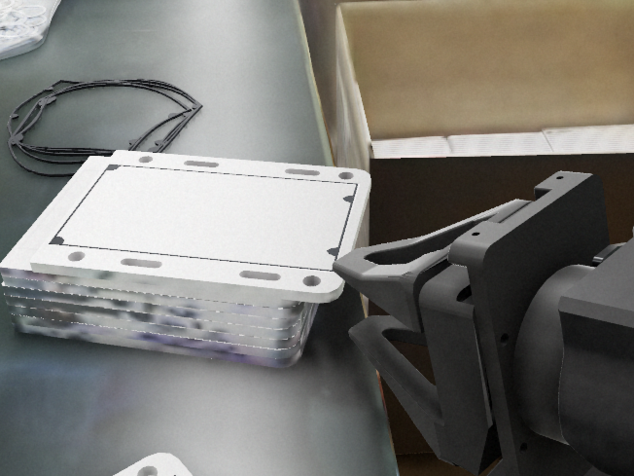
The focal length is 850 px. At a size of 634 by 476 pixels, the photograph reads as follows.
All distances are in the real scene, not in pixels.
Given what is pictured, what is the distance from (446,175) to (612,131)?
541 mm

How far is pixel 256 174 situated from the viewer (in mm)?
446

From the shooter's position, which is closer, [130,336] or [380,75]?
[130,336]

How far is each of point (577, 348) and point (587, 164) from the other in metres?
0.631

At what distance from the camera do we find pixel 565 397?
0.239m

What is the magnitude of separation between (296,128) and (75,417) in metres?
0.277

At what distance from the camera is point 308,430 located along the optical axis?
1.190 ft

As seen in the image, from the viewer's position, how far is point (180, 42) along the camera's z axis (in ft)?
2.348

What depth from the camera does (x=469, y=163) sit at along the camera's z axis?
81.9cm

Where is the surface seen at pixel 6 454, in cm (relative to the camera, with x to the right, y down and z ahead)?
(-13.0, 9.0, 35.6)

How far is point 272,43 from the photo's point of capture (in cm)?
70.9

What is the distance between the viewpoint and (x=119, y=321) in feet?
1.308

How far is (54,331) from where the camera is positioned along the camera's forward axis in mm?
412

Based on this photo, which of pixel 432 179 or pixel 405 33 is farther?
pixel 405 33

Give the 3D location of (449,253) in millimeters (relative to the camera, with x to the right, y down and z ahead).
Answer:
(39, 5, 253)

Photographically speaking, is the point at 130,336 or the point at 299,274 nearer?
the point at 299,274

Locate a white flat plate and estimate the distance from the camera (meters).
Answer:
(199,212), 0.417 meters

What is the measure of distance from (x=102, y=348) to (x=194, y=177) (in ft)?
0.329
